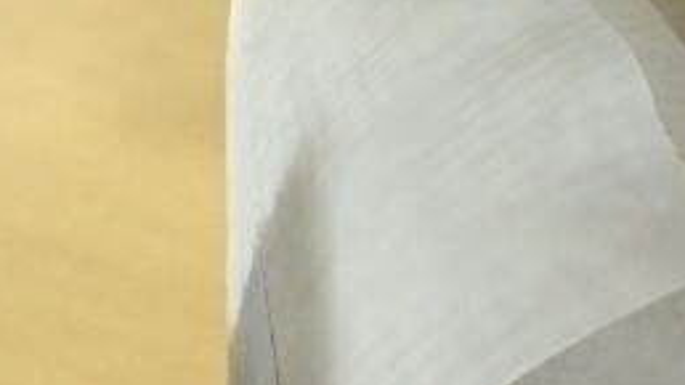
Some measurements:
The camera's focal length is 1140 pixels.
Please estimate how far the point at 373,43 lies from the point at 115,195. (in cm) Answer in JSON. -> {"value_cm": 27.3}
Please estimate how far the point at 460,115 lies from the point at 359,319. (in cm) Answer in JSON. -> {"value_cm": 1.7}
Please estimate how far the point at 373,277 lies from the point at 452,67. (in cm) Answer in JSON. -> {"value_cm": 2.0}
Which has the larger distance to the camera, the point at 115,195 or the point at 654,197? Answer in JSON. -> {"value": "point at 115,195"}
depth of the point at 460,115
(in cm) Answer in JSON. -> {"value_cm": 7.8}
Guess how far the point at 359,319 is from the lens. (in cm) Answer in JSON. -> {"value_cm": 7.0}
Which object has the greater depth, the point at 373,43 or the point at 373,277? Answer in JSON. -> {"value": "point at 373,43"}
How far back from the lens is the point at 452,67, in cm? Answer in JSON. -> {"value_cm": 8.4}
